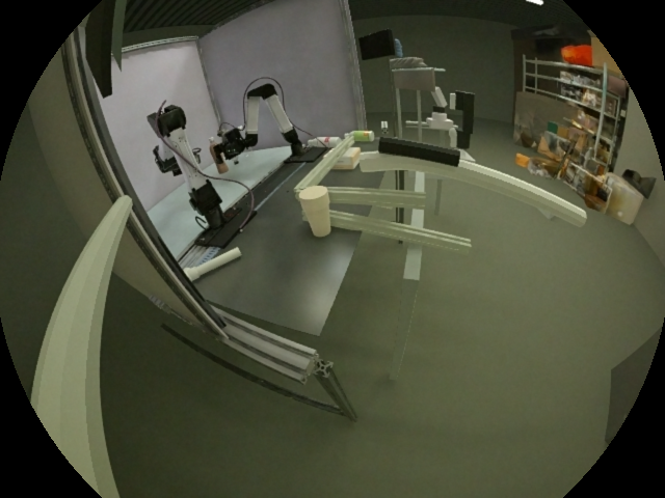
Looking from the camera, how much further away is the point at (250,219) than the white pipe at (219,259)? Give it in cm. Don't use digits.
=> Seventeen centimetres.
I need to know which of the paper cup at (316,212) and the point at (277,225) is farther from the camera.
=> The point at (277,225).
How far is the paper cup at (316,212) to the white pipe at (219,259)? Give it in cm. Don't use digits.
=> Twenty-seven centimetres.
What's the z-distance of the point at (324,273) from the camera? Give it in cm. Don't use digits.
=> Forty-nine centimetres.
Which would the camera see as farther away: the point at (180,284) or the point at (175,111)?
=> The point at (175,111).
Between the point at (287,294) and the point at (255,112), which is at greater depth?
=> The point at (255,112).
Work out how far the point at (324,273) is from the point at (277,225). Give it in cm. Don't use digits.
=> Twenty-five centimetres.
